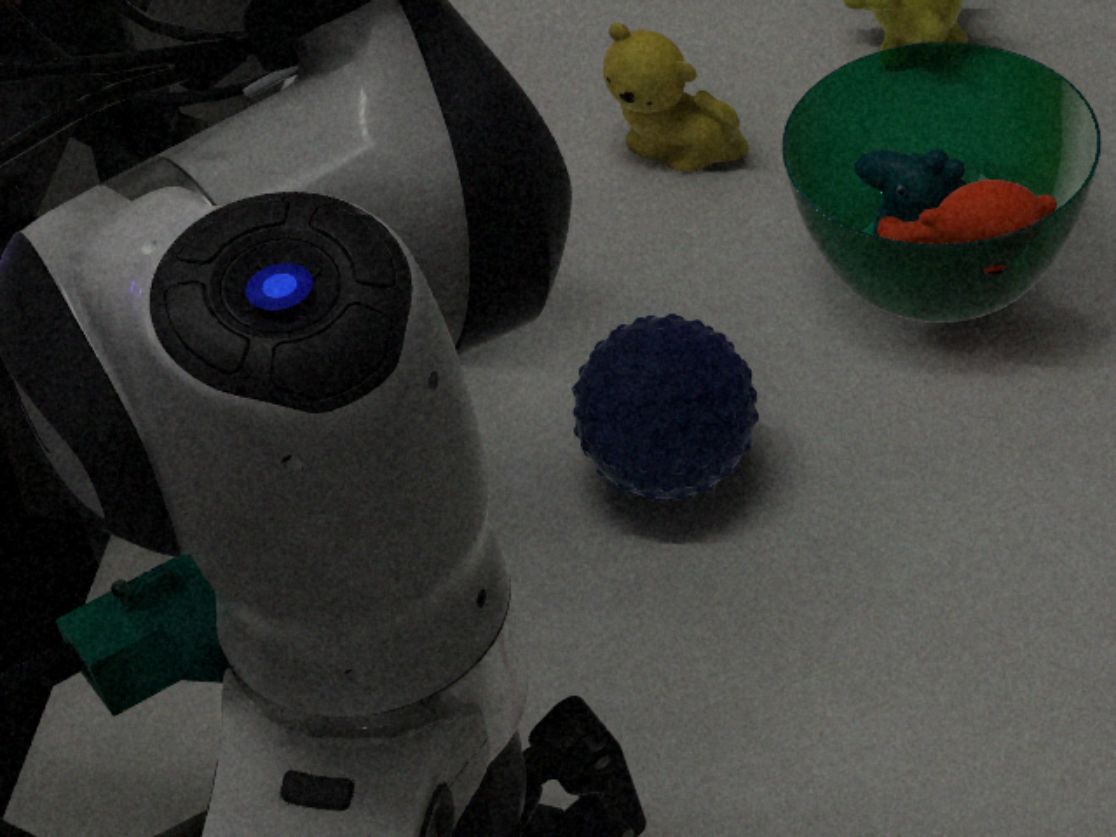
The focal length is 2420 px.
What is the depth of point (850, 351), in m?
1.183
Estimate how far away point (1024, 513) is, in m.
1.100
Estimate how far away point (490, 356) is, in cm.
120.9
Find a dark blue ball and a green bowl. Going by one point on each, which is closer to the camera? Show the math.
Dark blue ball: at (640, 412), depth ~ 107.2 cm
Green bowl: at (1041, 154), depth ~ 120.6 cm
Comparison: 107.2 < 120.6
Answer: dark blue ball
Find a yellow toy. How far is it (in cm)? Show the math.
Location: (684, 117)
Edges: (607, 48), (712, 163)
Size in pixels = sqrt((712 - 607)**2 + (163 - 48)**2) = 156 px
Physical size ~ 8.5 cm
Depth = focal length * physical size / size in pixels = 2420 * 8.5 / 156 = 131.9 cm
